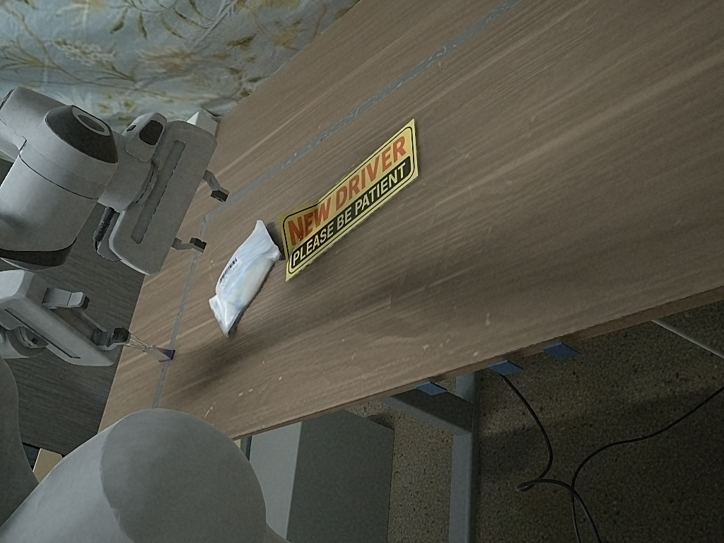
Between the binder clip @ (x=160, y=354) and the spot at pixel (x=335, y=86), the distance is 52.0cm.
Out of the bumper sticker @ (x=366, y=184) and the binder clip @ (x=160, y=354), closest to the camera is the bumper sticker.
From the lens, the white package @ (x=233, y=296) is about 122.4cm away.
From the viewpoint of this photo, the spot at pixel (x=633, y=481) is 167.8cm away.
When the spot at pixel (x=310, y=369) and the spot at pixel (x=681, y=301) are compared by distance to the camera, the closer is the spot at pixel (x=681, y=301).
